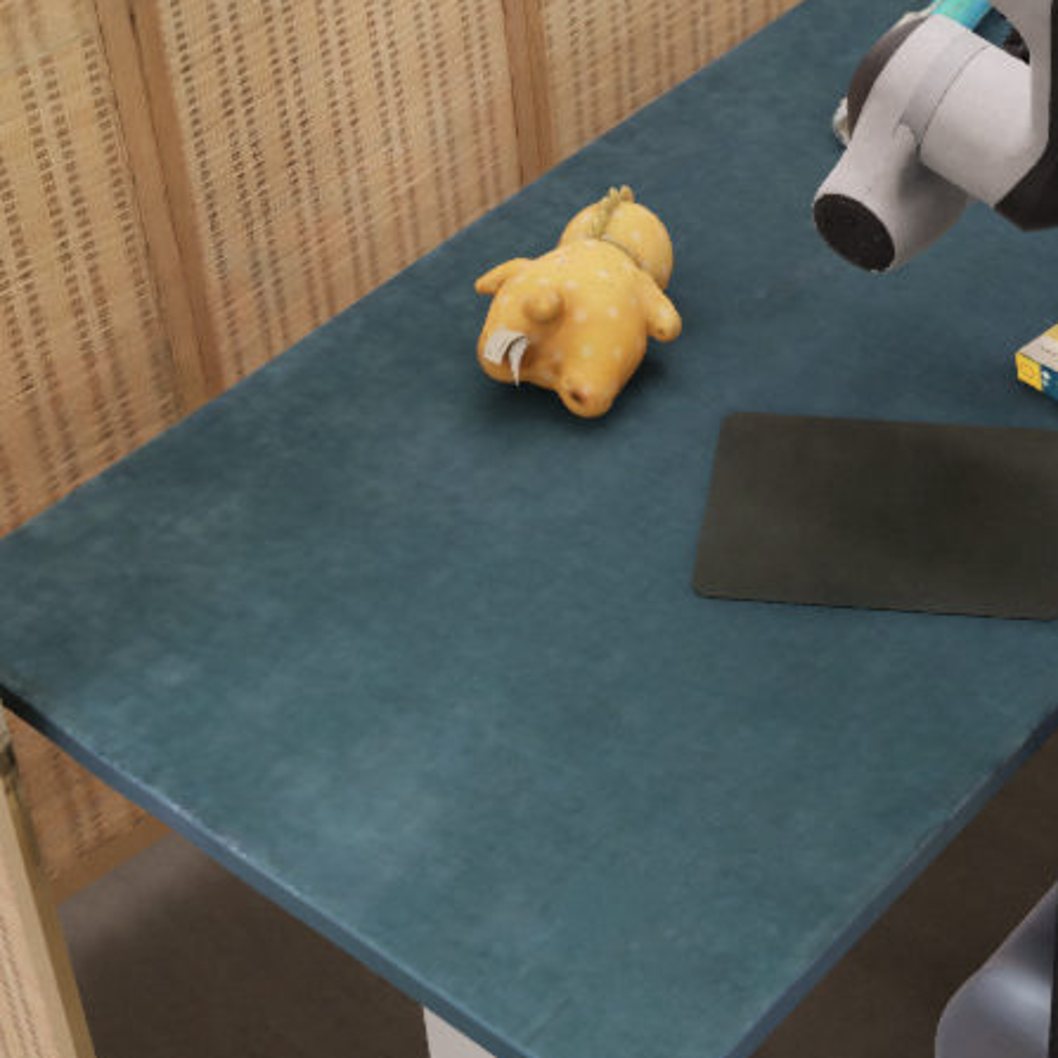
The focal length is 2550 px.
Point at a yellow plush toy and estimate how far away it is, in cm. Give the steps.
Location: (614, 259)
Endpoints: (545, 255), (628, 378)
Apparent size = √((628 − 545)² + (378 − 255)²) = 148 px
Actual size ≈ 11.7 cm
Distance from the camera = focal length × actual size ÷ apparent size = 2550 × 11.7 ÷ 148 = 201.6 cm
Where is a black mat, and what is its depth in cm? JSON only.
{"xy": [936, 481], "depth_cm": 188.5}
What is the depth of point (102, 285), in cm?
227.1
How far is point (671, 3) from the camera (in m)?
2.810
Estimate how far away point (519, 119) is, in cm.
266.1
